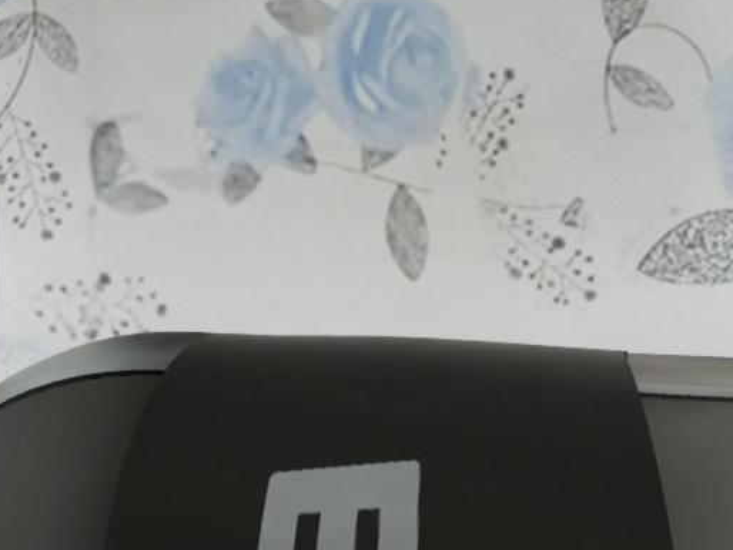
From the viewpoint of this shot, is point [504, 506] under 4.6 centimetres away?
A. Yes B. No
B. No
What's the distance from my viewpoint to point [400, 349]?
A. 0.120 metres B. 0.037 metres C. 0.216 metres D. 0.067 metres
A. 0.120 metres
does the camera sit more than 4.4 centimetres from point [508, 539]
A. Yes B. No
A. Yes
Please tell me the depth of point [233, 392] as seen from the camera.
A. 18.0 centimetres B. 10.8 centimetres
B. 10.8 centimetres
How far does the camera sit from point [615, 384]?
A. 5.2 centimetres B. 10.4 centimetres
B. 10.4 centimetres
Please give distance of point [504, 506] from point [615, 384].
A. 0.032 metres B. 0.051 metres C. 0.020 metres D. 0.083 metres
A. 0.032 metres
